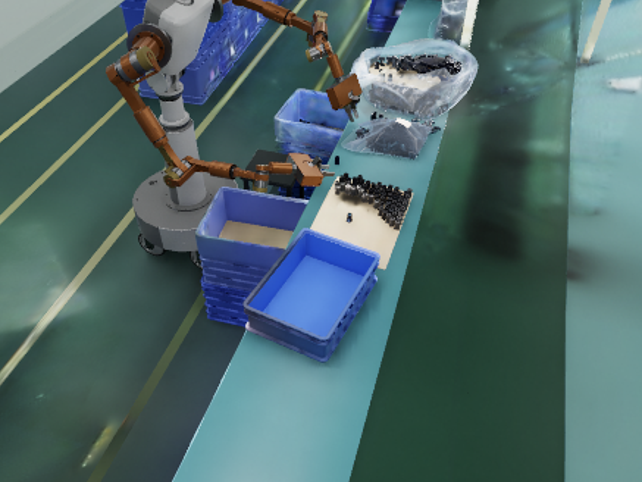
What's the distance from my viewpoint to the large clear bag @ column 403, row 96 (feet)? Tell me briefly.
Estimated at 8.8 feet.
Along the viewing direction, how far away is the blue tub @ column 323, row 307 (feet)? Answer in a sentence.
The camera is 6.0 feet from the blue tub @ column 323, row 307.
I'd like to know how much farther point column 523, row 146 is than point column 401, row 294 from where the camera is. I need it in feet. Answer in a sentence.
It's 2.2 feet deeper.
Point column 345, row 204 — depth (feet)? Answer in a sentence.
The depth is 7.3 feet.
